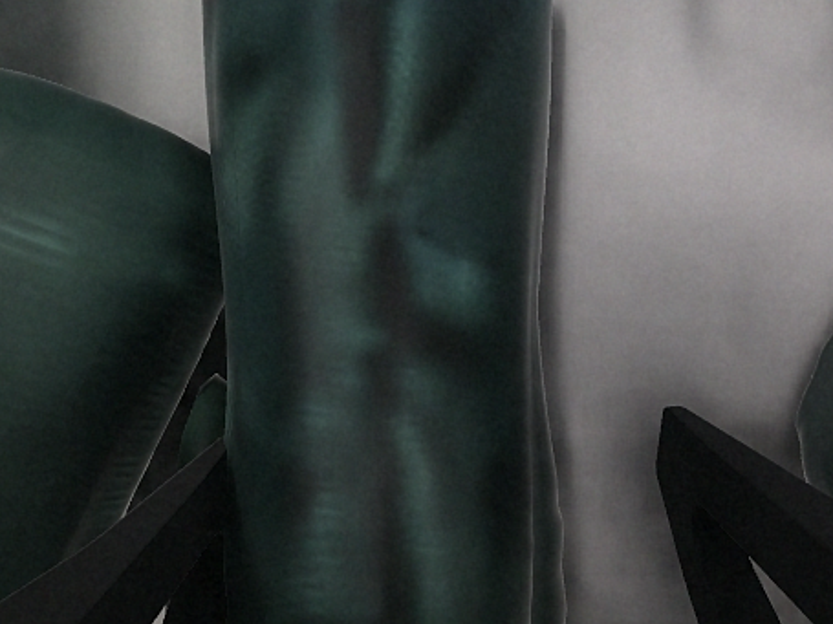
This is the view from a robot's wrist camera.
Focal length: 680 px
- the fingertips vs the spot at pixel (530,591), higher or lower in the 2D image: higher
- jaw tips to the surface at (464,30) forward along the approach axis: 17 millimetres
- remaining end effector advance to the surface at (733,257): 34 millimetres
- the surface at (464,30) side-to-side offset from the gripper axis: right 2 millimetres
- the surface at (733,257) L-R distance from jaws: right 58 millimetres
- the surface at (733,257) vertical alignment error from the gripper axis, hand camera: up 18 millimetres
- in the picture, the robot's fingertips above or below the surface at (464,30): below
